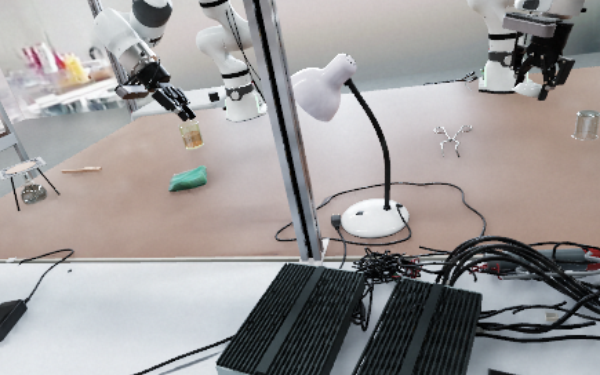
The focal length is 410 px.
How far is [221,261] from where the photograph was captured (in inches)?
34.80

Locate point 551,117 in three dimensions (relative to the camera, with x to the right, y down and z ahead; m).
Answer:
(0.755, -0.210, 1.202)

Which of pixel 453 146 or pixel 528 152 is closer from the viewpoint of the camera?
pixel 528 152

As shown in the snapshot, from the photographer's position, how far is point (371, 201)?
930 mm

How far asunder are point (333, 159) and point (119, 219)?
2.032 ft

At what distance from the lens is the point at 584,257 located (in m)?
0.640

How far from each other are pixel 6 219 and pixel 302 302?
3.581 ft

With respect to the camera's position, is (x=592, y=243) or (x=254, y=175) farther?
(x=254, y=175)

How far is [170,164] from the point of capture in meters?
1.443

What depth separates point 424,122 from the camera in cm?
136.2

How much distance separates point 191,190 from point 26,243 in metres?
0.433

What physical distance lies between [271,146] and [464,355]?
3.300 feet

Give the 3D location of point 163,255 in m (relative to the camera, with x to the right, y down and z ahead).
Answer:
(-0.303, 0.150, 0.935)

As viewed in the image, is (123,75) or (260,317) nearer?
(260,317)

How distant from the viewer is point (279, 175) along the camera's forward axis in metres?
1.196

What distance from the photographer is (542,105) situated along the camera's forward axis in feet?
4.263

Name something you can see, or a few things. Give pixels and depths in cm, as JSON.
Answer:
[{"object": "grey square stand", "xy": [8, 171], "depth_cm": 131.2}, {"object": "power adapter", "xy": [2, 317], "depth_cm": 79.6}, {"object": "white desk lamp", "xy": [326, 84], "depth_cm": 78.0}, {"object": "computer", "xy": [244, 345], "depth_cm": 61.1}]

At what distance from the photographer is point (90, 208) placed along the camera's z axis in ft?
4.054
